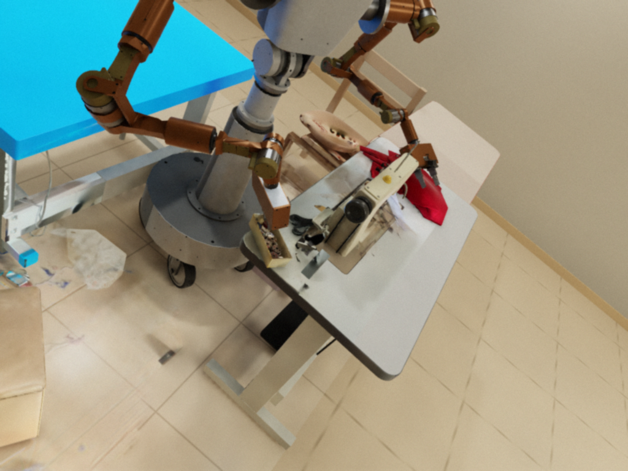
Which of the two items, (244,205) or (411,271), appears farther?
(244,205)

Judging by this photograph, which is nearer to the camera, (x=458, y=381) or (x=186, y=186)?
(x=186, y=186)

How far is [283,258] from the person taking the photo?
1165mm

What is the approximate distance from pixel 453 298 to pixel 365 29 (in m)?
1.823

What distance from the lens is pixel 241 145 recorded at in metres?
0.951

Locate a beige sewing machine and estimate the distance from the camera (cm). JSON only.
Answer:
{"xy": [368, 230], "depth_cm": 149.3}

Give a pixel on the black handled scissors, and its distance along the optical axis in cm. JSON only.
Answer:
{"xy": [298, 225], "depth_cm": 133.1}

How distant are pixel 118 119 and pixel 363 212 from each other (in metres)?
0.615

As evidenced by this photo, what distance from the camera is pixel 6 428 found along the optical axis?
120.3cm

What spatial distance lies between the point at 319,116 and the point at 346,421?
1631 mm

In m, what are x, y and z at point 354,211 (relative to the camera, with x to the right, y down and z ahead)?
(0.108, -0.062, 1.203)

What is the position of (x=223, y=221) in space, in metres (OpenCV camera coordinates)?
(-0.364, -0.056, 1.830)

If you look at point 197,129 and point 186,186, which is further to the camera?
point 186,186

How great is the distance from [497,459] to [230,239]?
1.611 meters

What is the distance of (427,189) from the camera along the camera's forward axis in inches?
70.79

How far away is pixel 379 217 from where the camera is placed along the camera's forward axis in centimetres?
157.6

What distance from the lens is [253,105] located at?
154.6cm

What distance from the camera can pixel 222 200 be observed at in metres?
1.787

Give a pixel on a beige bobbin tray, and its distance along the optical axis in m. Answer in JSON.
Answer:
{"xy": [267, 260], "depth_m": 1.168}

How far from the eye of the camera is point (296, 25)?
49.96 inches
